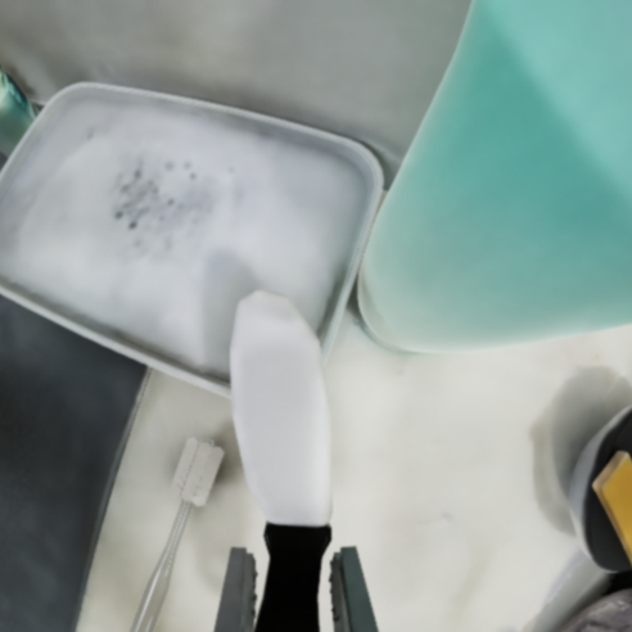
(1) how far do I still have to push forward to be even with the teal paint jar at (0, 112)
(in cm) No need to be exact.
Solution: 12 centimetres
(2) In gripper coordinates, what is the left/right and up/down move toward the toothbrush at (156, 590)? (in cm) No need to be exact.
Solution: 6 centimetres left, then 8 centimetres down
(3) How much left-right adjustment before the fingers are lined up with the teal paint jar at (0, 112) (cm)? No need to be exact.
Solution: 15 centimetres left
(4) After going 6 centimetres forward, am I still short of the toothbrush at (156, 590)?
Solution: no
